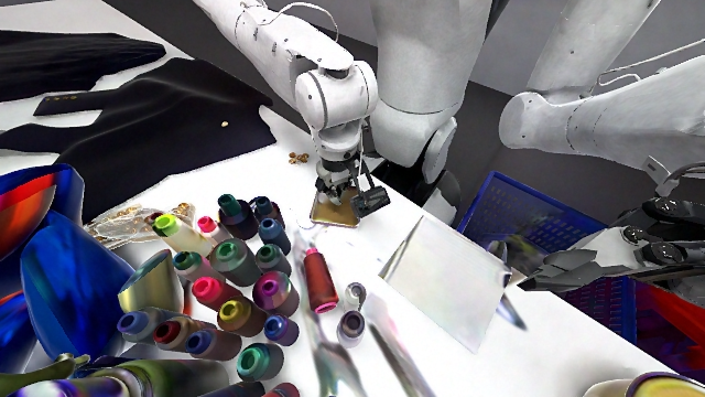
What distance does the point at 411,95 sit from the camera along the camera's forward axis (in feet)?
1.587

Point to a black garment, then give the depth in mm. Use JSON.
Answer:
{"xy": [216, 116], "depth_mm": 676}

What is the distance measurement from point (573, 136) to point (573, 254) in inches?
11.99

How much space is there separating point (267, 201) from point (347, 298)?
0.222 metres

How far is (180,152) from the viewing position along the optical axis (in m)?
0.592

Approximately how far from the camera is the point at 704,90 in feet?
0.588

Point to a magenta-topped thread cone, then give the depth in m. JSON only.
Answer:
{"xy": [270, 286], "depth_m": 0.324}

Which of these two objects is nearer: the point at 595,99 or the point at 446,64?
the point at 595,99

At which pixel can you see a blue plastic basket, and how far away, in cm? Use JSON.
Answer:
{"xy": [562, 214], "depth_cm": 98.8}

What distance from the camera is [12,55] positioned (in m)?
0.814

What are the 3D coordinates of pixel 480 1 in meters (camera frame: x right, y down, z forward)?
(0.189, -0.290, 0.321)

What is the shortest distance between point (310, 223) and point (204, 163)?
1.127 feet

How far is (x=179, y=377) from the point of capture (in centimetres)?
22.9

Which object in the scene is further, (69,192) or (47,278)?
(69,192)

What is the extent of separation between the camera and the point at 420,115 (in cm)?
51.6

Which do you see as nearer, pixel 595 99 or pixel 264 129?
pixel 595 99

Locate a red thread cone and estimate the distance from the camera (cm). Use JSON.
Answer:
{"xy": [320, 293], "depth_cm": 36.4}

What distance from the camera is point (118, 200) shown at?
19.60 inches

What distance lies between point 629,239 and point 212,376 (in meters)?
0.422

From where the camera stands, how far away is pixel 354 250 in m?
0.464

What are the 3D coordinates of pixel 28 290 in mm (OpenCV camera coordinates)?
(-336, 95, 225)
